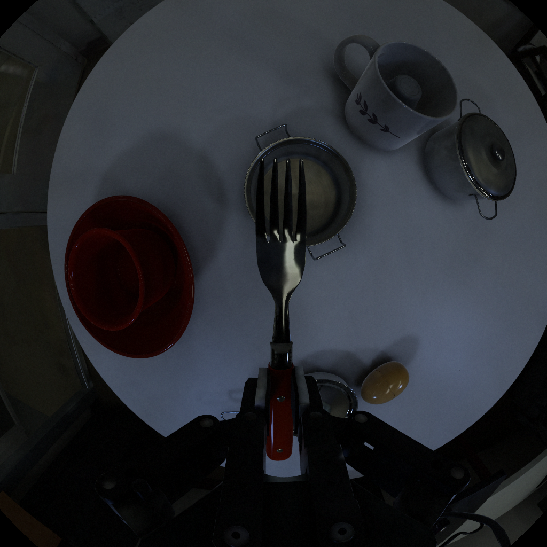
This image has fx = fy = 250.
The white mug located at (384,120) vs the red cup located at (130,279), which is nearer the lens? Use a full sentence. -> Of the white mug located at (384,120) and the red cup located at (130,279), nearest the camera position is the white mug.
Would you say the fork located at (285,270) sits under 99mm away from the camera? -> No.
Which is closest to the camera between the lid located at (494,166) and the steel pot located at (442,150)? Use a full sentence. -> Checking the lid located at (494,166) against the steel pot located at (442,150), the one with less depth is the lid.
Now determine: point (320,13) or point (369,491), which is farther from the camera? Use a full sentence. -> Between point (320,13) and point (369,491), the object deeper in the scene is point (369,491).
What's the depth of point (123,71) in this frame? Use a full sentence. -> From where the picture was taken, point (123,71) is about 213mm away.
